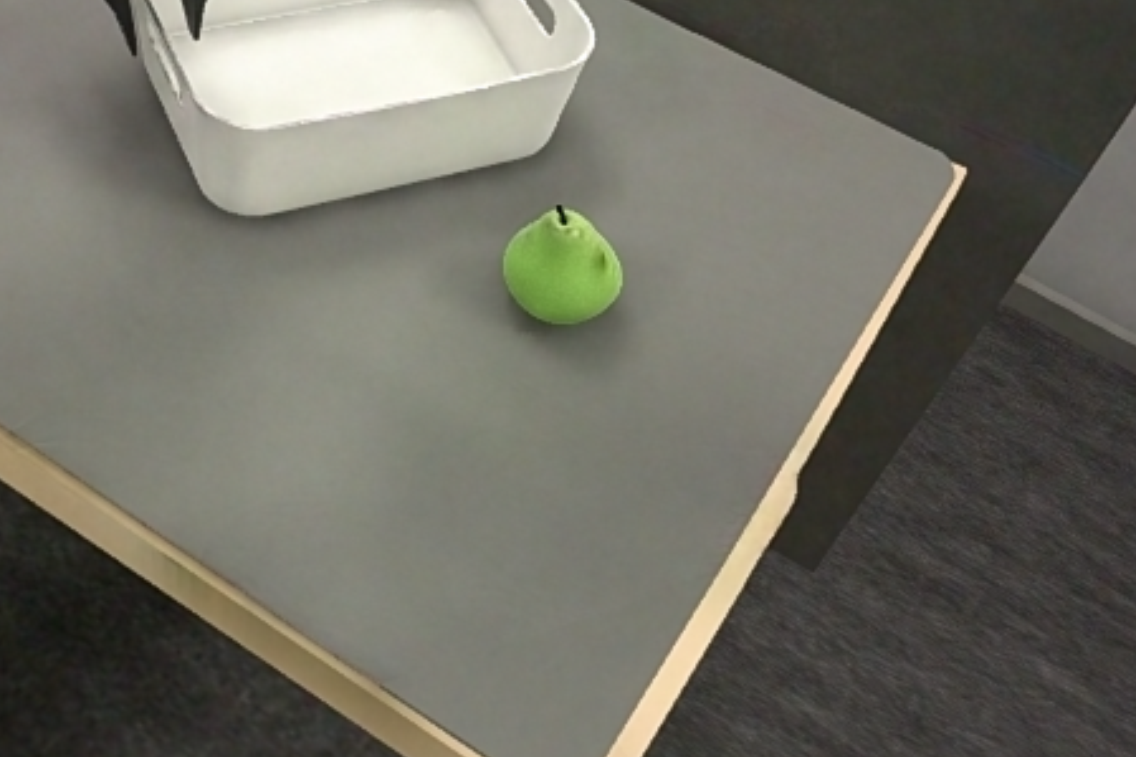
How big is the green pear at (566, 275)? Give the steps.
Physical size ≈ 7.1 cm
Edges: (521, 230), (602, 311)
Size in the image = √((602 - 521)² + (311 - 230)²) = 115 px
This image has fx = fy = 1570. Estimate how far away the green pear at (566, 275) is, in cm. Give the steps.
Depth = focal length × physical size / size in the image = 1570 × 7.1 / 115 = 96.9 cm
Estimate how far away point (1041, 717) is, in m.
1.77
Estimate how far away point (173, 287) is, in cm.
99.0
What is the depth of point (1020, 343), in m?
2.12
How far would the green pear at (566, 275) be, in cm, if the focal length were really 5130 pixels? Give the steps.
Depth = focal length × physical size / size in the image = 5130 × 7.1 / 115 = 316.7 cm
